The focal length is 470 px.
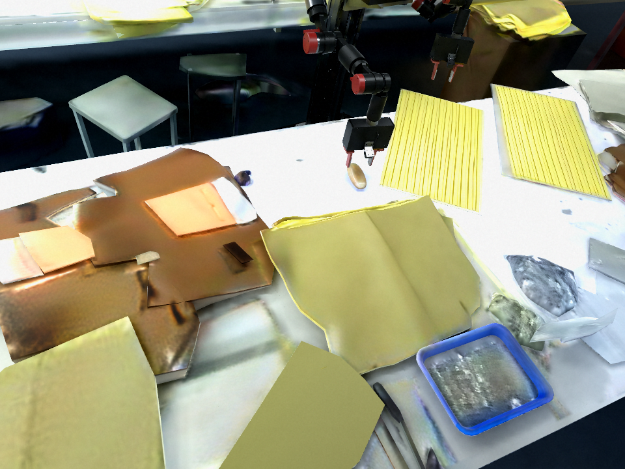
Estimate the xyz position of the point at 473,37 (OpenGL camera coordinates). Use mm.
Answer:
(1015, 1247, -3049)

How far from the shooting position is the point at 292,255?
1.292m

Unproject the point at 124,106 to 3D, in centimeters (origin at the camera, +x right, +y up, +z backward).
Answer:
(-79.6, 54.2, -196.7)

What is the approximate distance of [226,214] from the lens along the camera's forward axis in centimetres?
138.2

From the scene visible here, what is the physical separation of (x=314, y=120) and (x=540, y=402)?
64.65 inches

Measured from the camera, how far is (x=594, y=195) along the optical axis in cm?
177.3

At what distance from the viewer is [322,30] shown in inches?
58.12

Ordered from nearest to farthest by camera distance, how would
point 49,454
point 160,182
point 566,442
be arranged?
point 49,454
point 160,182
point 566,442

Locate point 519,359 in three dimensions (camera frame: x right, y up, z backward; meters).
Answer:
(0.526, -0.320, -1.236)

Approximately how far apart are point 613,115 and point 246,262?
1.800 m

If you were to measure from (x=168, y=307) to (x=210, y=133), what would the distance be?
1.962 metres

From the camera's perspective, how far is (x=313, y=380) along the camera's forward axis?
1084 mm

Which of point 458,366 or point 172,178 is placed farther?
point 172,178

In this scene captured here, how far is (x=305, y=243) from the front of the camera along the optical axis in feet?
4.376

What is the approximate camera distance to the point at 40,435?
0.865 meters

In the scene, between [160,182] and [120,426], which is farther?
[160,182]

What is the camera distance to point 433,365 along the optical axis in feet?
3.897

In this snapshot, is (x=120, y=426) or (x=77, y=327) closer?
(x=120, y=426)

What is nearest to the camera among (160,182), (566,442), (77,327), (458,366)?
(77,327)

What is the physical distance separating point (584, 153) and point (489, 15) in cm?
139.5

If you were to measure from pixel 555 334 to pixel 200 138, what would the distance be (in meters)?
2.202

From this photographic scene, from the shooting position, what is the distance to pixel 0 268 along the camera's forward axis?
1.053 metres

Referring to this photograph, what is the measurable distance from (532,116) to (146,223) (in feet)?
5.472
